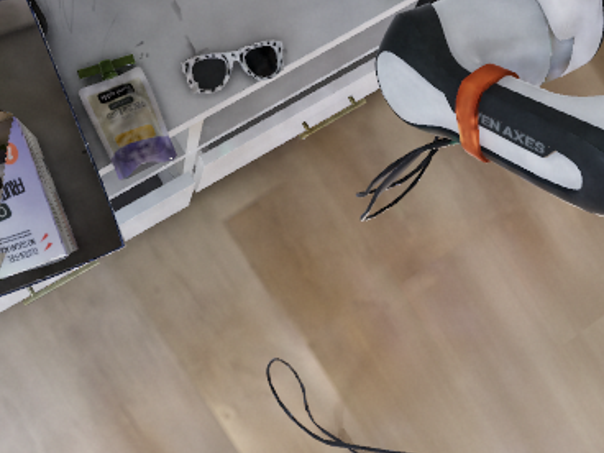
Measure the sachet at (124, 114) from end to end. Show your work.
True span ≈ 12.9 cm
Edge pixels: (102, 61), (147, 168)
Apparent span = √((147 - 102)² + (168 - 61)²) = 116 px
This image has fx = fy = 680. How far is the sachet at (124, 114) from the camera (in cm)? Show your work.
Depth = focal length × true span / apparent span = 680 × 12.9 / 116 = 75.6 cm
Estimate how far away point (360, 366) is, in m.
1.39
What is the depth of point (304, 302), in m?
1.39
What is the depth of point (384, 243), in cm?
141.9
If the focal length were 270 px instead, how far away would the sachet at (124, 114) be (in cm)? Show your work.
Depth = focal length × true span / apparent span = 270 × 12.9 / 116 = 30.0 cm
